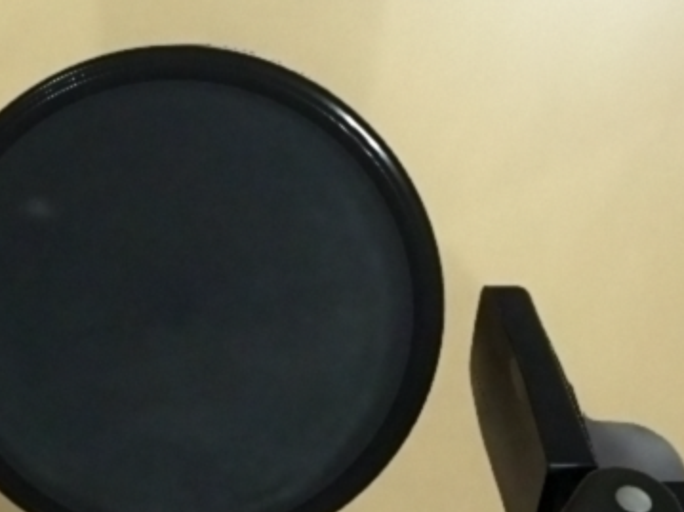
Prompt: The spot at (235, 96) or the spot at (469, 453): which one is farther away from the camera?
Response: the spot at (469, 453)

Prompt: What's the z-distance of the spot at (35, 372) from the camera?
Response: 4.7 inches

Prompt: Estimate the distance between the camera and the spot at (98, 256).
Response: 4.6 inches

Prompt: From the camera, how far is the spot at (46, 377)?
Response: 4.7 inches

